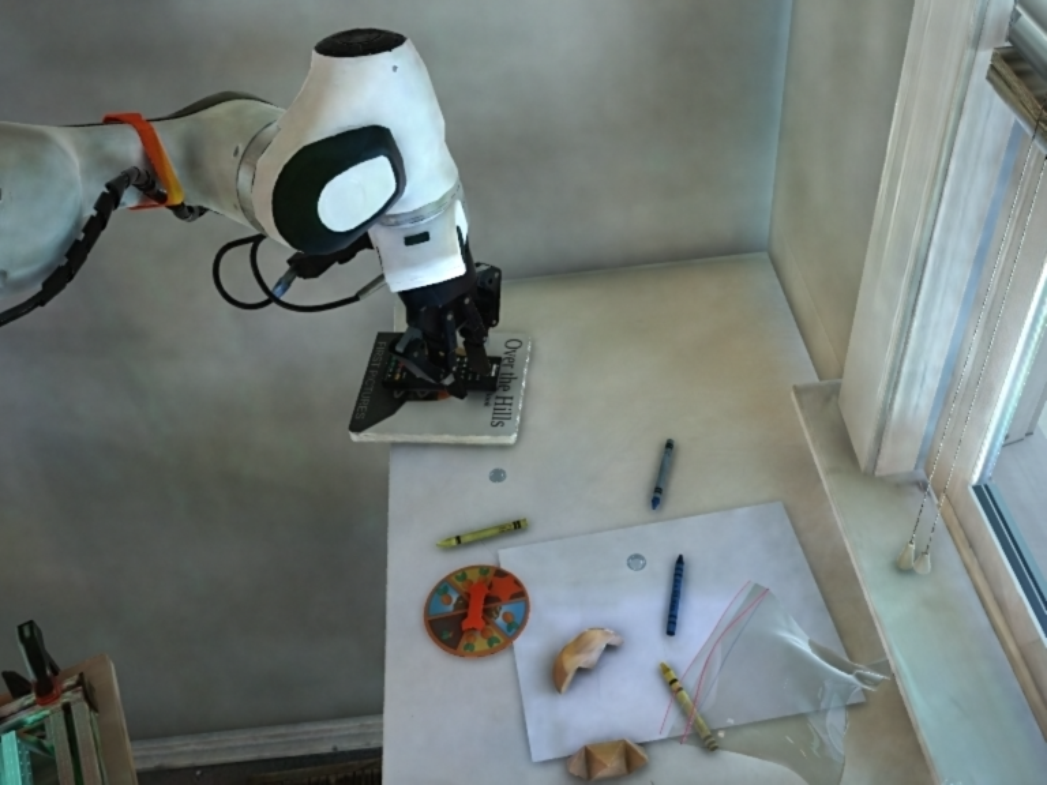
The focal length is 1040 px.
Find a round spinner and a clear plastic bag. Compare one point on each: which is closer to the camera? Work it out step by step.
Round spinner: at (486, 609), depth ≈ 94.7 cm
Clear plastic bag: at (749, 679), depth ≈ 81.8 cm
Comparison: 81.8 < 94.7
Answer: clear plastic bag
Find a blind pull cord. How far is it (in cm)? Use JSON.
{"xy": [903, 563], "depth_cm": 84.8}
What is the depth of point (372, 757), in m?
2.011
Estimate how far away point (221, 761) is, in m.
2.022
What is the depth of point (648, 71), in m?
1.105
